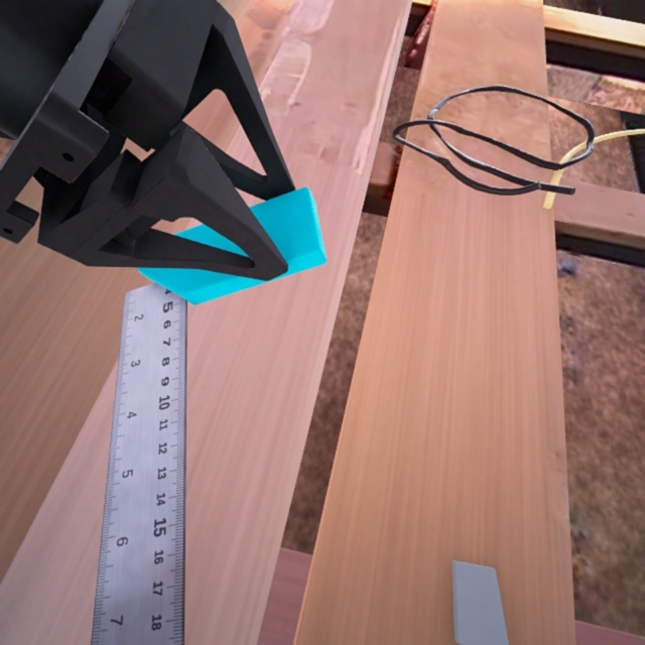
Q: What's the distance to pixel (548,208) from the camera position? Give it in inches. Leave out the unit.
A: 18.6
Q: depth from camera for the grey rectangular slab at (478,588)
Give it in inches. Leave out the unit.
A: 11.2
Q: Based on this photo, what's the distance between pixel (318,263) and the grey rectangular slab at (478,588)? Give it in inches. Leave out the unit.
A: 10.4
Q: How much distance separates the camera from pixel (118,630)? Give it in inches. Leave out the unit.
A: 5.6
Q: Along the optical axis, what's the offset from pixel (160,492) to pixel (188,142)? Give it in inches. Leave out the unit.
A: -1.8
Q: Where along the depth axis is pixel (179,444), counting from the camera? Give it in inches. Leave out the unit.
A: 6.5
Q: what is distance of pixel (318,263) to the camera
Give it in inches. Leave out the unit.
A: 7.4
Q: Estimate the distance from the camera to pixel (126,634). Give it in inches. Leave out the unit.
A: 5.5
